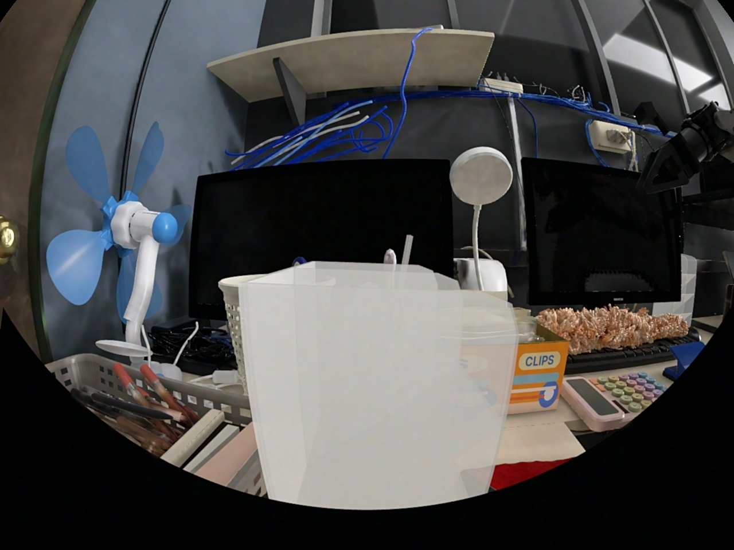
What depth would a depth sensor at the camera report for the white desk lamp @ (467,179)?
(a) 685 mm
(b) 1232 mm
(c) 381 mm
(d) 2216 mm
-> (c)
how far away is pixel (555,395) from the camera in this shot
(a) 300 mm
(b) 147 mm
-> (a)
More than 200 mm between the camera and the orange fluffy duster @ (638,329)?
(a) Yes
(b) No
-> (a)
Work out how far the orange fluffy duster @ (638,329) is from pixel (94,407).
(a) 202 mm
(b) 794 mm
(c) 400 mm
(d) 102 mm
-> (b)
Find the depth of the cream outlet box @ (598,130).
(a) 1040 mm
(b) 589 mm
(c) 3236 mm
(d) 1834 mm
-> (b)
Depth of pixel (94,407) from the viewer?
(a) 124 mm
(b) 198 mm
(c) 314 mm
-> (b)
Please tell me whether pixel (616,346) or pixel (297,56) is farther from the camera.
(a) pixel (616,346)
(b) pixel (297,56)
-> (b)
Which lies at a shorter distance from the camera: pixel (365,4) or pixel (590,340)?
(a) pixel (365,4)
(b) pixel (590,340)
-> (b)
